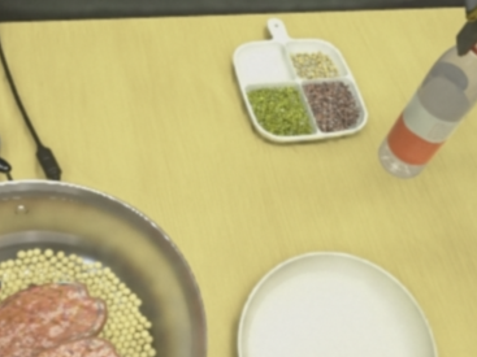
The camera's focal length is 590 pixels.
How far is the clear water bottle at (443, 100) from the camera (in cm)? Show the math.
True span ≈ 6.0 cm
Edge pixels: (419, 83), (465, 117)
Span in the image = √((465 − 419)² + (117 − 83)²) = 57 px
Distance = focal length × true span ÷ span in the image = 590 × 6.0 ÷ 57 = 62.1 cm
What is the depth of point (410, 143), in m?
0.679
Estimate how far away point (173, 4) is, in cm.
89.8
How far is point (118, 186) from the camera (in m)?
0.672
